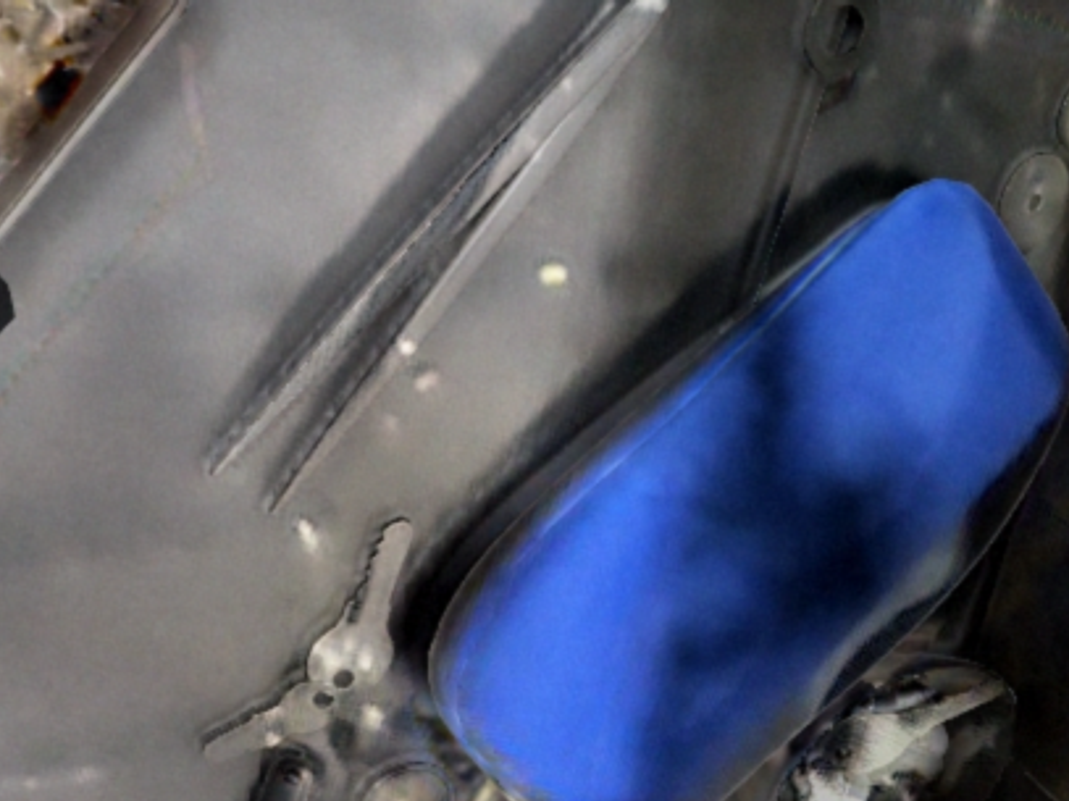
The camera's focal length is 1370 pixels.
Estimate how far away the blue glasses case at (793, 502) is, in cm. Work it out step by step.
Physical size ≈ 15.9 cm
Edges: (487, 777), (1039, 283)
Size in pixels = √((1039 − 487)² + (777 − 283)²) = 741 px
Distance = focal length × physical size / size in pixels = 1370 × 15.9 / 741 = 29.4 cm
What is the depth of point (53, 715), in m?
0.285
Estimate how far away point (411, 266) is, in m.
0.263
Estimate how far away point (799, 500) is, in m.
0.289
